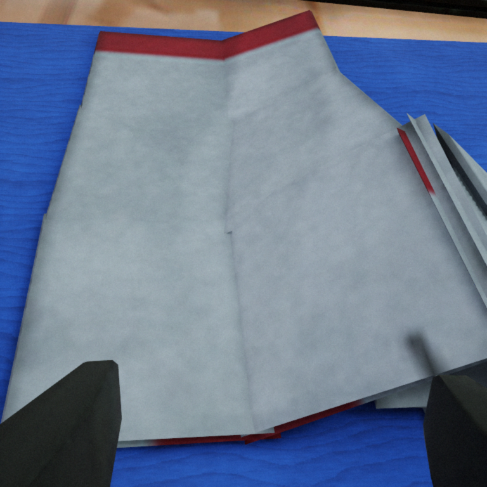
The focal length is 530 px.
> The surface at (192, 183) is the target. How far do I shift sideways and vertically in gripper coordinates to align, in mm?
left: 26 mm; down: 14 mm
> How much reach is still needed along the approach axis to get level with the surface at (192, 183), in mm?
162 mm
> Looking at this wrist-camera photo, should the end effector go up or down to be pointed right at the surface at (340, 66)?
up
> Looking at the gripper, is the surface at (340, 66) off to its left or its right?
right
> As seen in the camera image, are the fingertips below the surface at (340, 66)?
yes
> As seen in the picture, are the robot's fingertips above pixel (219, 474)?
yes
